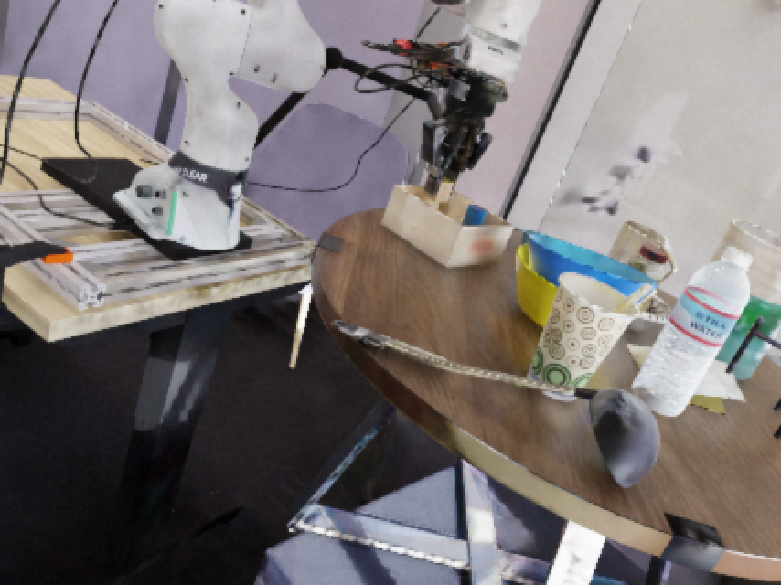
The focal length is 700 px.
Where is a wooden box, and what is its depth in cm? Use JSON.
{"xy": [408, 203], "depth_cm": 96.5}
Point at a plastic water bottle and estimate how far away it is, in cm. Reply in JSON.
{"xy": [684, 329], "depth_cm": 74.6}
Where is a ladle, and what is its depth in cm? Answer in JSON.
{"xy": [624, 434], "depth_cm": 58.1}
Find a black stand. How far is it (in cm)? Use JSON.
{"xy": [772, 342], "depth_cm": 87.5}
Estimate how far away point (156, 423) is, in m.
1.276
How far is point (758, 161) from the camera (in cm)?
229.1
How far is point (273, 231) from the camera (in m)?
1.390
